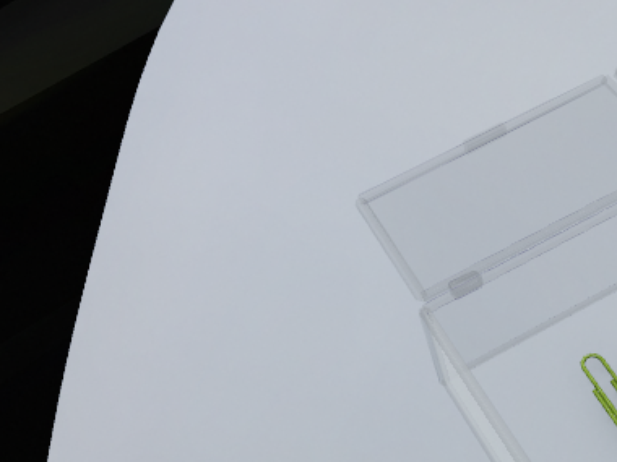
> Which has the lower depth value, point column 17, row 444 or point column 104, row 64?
Point column 104, row 64, by the look of it.
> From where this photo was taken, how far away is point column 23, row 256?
42.3 inches.
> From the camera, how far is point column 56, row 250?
Estimated at 43.0 inches.
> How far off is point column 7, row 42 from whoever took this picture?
Somewhere near 41.1 inches.
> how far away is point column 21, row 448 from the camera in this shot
Point column 21, row 448 sits about 45.8 inches away.
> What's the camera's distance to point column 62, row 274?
Roughly 44.0 inches from the viewpoint.
